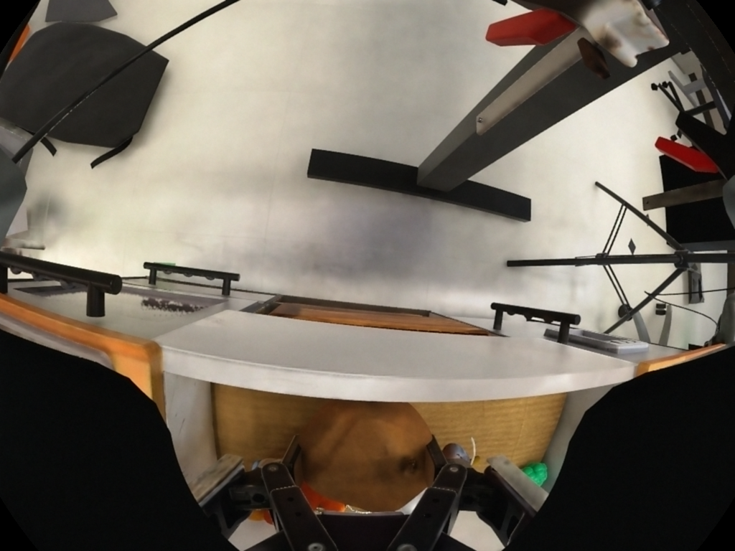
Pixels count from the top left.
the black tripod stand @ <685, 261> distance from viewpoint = 15.9 inches.
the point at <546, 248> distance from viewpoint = 30.9 inches.
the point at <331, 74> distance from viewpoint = 26.6 inches.
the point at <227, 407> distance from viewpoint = 7.2 inches.
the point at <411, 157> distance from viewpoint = 28.0 inches.
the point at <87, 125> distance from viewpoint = 18.7 inches.
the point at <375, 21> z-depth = 27.3 inches.
